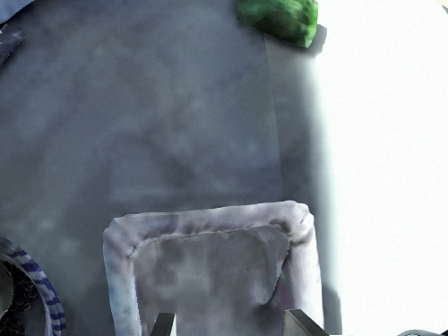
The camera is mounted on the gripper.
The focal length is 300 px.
Let me know the depth of the green packet. In m, please. Return JSON. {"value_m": 0.308}
Which side of the fingers is the green packet on, and how far over (m)? Return JSON. Positive means right. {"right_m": 0.098}
alignment move for the spot at (67, 187) (m)? Return JSON. Count right and down as positive. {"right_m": -0.131, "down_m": -0.068}
